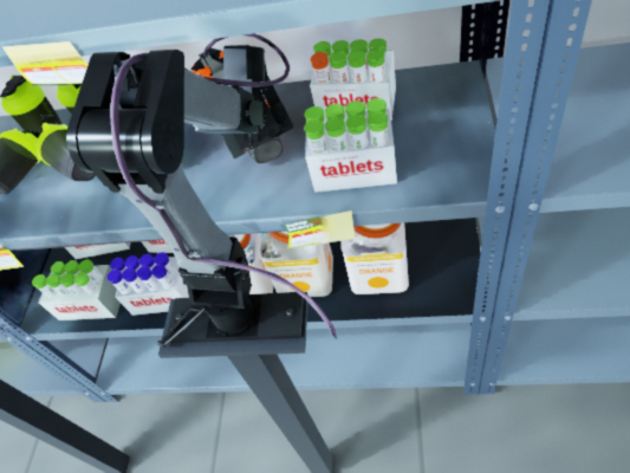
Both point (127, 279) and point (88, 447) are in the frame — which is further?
point (88, 447)

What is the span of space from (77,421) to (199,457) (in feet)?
1.461

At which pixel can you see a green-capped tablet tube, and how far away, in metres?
(335, 133), 0.852 metres

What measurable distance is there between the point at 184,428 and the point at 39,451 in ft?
1.557

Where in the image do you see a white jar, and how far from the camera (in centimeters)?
(370, 267), 116.2 centimeters

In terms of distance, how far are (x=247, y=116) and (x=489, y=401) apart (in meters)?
1.184

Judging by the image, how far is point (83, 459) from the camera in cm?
146.5

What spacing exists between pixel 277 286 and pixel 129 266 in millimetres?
342

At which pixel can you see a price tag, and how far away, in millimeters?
(53, 69), 695 millimeters

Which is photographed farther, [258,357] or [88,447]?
[88,447]

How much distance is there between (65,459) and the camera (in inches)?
65.32

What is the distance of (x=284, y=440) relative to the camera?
5.171 ft

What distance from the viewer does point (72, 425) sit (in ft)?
4.488

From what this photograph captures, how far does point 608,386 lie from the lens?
150.7 cm

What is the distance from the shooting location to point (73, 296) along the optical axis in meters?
1.295

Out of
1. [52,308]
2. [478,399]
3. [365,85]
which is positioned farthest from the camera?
[478,399]

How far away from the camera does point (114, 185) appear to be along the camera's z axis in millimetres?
549

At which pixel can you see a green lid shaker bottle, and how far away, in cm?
(1, 161), 106.1 cm

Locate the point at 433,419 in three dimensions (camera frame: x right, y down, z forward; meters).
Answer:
(0.339, 0.523, 1.538)

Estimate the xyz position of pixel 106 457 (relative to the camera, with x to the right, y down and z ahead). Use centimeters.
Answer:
(-58.3, 61.8, 150.8)

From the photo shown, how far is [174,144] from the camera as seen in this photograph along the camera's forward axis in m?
0.532
